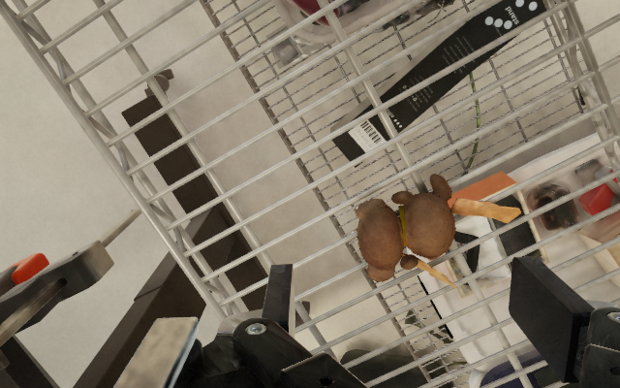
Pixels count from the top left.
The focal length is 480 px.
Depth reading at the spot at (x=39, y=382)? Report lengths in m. 0.296 metres
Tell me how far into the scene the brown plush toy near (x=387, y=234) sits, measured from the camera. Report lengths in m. 0.259 metres
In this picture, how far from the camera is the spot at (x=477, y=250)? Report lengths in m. 0.672 metres
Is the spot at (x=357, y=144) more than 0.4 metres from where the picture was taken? yep
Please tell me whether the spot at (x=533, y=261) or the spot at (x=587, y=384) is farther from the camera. the spot at (x=533, y=261)
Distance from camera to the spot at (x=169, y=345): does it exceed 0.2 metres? nope
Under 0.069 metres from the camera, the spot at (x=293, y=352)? nope
